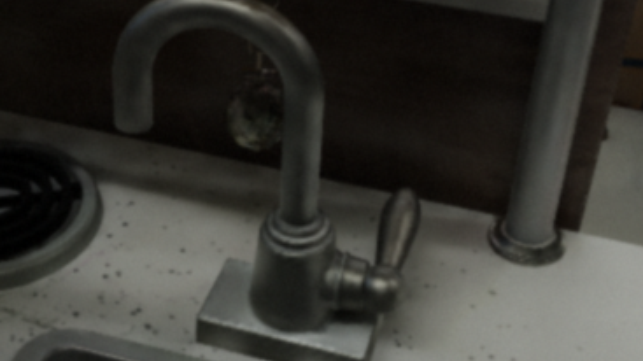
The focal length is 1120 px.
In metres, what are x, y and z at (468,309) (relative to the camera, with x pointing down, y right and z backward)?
(0.071, 0.081, -0.622)

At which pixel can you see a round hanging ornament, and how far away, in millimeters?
[263, 121], 631 millimeters

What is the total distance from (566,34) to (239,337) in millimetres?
227

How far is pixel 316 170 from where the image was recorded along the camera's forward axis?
21.05 inches

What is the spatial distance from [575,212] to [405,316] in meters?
0.132

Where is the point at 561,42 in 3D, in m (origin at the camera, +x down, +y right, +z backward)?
(-0.070, 0.122, -0.577)

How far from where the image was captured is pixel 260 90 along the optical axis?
62.5 cm

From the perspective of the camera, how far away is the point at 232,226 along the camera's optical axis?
2.186ft

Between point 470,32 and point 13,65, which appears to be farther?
point 13,65

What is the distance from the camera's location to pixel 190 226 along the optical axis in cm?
66.4

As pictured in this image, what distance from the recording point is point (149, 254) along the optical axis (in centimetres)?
64.2

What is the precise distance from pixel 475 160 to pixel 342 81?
9.2 centimetres

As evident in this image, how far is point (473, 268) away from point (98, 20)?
27.3cm

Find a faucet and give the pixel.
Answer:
(155,23)

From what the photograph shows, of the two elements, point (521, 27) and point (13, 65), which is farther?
point (13, 65)

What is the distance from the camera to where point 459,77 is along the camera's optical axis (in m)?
0.645

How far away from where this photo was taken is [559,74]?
587 mm

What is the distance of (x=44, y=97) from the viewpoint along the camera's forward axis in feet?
2.405
